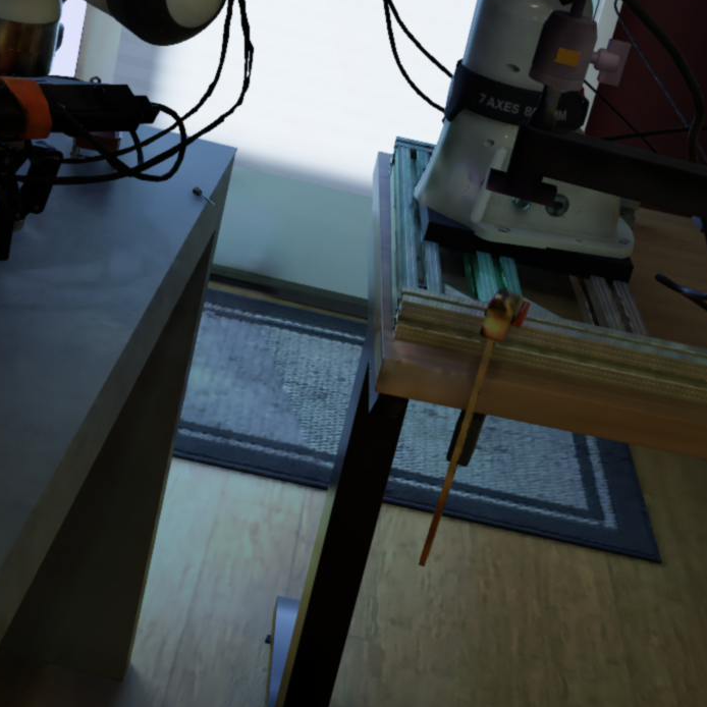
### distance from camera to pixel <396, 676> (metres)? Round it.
about 2.2m

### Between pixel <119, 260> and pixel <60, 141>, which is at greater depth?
pixel <60, 141>

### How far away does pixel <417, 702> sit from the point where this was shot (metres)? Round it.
about 2.1m

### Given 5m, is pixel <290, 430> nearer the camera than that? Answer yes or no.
yes

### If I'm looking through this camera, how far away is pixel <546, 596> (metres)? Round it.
about 2.5m

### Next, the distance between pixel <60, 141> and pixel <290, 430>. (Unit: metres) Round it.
about 1.2m

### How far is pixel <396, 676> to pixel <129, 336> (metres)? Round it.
about 1.1m

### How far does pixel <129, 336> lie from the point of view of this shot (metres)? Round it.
about 1.2m

